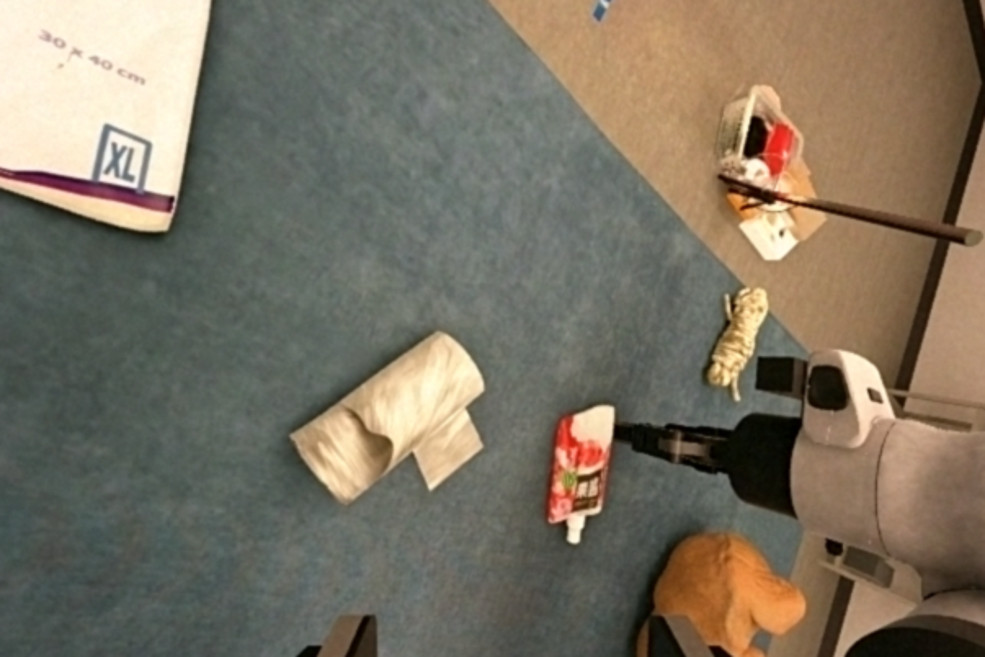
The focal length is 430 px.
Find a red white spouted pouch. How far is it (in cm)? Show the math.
Pixel: (583, 450)
Edges: (571, 527), (588, 410)
Apparent span = √((588 - 571)² + (527 - 410)²) = 118 px
Real span ≈ 13.8 cm
Depth = focal length × real span / apparent span = 430 × 13.8 / 118 = 50.3 cm
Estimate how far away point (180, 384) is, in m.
0.301
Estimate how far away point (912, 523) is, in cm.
24.1
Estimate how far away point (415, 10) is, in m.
0.362
